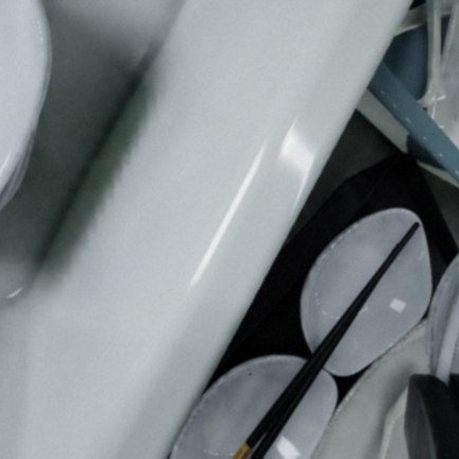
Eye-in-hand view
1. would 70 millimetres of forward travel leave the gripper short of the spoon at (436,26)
Yes
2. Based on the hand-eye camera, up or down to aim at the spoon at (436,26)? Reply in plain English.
To point right at the spoon at (436,26), the image-frame shift for the gripper is up.
